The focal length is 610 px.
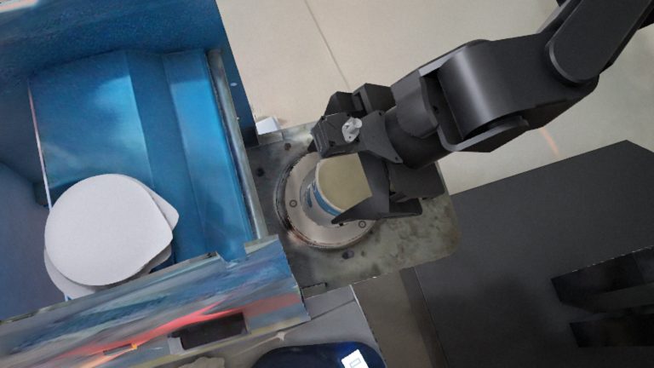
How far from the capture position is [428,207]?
646 mm

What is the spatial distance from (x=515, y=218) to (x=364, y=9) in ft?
2.478

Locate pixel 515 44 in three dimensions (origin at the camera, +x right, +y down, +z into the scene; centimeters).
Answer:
(14.0, -10.3, 45.5)

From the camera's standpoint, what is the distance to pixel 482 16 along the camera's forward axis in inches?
67.32

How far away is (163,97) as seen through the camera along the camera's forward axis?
1.530ft

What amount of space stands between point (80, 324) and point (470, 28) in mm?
1540

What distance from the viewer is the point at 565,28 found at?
45.8cm

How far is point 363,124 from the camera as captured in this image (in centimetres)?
47.6

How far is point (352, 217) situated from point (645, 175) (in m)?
1.043

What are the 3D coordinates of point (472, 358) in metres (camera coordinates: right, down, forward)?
(0.291, 0.349, 1.229)

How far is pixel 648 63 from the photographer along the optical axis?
1.674m

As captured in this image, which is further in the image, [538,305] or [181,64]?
[538,305]

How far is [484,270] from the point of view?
4.184ft

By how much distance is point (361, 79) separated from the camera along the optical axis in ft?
5.441

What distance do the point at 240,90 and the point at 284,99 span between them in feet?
3.554

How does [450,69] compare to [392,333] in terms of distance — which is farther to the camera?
[392,333]

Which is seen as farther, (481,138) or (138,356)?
(138,356)
